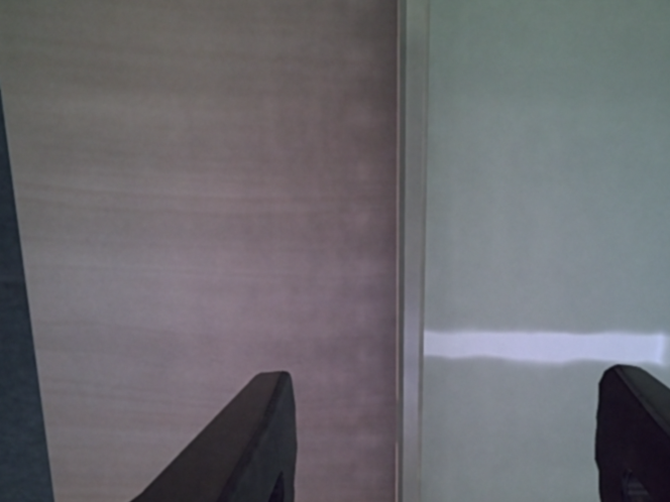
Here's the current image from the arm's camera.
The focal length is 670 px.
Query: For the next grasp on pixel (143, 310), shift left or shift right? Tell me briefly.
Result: Should be left.
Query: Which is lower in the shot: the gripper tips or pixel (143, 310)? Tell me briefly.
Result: In the shot, the gripper tips appear lower than pixel (143, 310).
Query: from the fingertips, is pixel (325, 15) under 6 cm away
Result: no
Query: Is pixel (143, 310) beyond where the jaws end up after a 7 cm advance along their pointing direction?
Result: yes
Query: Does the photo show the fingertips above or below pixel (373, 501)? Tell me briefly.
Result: In the photo, the fingertips are above pixel (373, 501).
